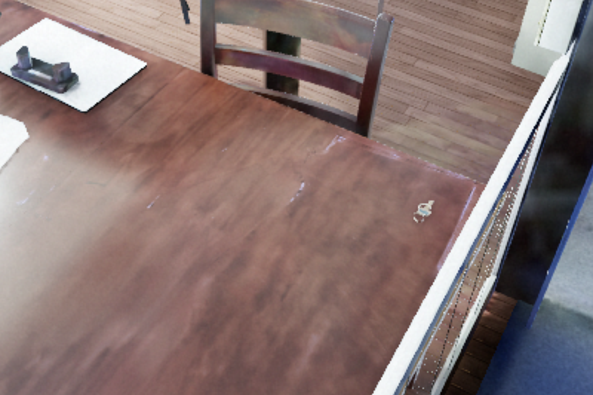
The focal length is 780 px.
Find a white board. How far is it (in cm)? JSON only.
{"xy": [57, 67], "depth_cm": 165.0}
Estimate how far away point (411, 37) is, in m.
3.228
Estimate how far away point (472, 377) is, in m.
2.180
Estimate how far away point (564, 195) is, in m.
2.018
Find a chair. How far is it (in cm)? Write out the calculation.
Location: (347, 34)
Endpoints: (200, 36), (382, 77)
Apparent size = √((382 − 200)² + (77 − 36)²) = 187 px
Real size ≈ 42.0 cm
Depth = focal length × real size ÷ apparent size = 780 × 42.0 ÷ 187 = 175.2 cm
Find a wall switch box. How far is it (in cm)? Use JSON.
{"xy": [565, 15], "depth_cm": 136.1}
